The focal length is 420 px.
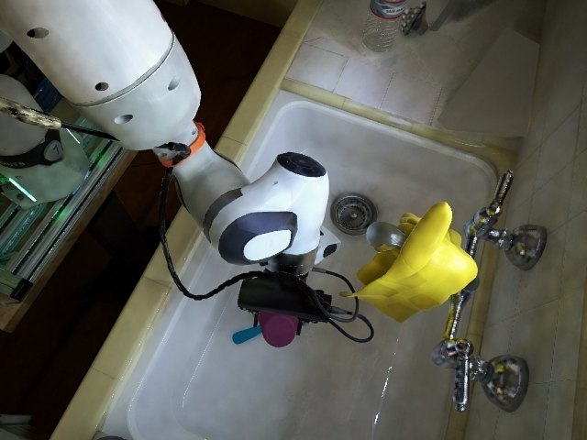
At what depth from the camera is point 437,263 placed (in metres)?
0.54

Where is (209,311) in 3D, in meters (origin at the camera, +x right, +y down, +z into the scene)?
(-0.166, 0.180, 0.840)

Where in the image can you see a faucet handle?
(462,396)

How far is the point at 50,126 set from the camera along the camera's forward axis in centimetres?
34.6

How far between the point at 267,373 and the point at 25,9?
711mm

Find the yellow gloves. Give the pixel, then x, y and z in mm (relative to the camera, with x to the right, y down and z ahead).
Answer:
(427, 276), at (175, 74, 554)

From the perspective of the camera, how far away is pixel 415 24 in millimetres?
955

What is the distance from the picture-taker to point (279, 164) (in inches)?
21.72

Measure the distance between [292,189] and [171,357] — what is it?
40.0cm

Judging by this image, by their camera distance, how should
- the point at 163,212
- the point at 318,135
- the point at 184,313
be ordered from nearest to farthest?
the point at 163,212
the point at 184,313
the point at 318,135

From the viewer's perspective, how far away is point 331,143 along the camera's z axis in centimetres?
101.2

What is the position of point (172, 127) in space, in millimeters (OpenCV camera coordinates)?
(-109, -83, 384)

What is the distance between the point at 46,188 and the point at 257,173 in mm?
404

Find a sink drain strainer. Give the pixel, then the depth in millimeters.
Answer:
[351,217], 1003 millimeters

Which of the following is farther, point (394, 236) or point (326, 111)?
point (326, 111)

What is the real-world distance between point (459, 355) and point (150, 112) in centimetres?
43.0

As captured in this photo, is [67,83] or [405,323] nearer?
[67,83]

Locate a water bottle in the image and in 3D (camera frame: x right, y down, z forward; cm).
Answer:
[374,29], at (17.3, -40.6, 90.6)

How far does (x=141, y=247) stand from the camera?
4.100ft

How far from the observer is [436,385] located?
2.400ft

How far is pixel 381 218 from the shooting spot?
0.99 m
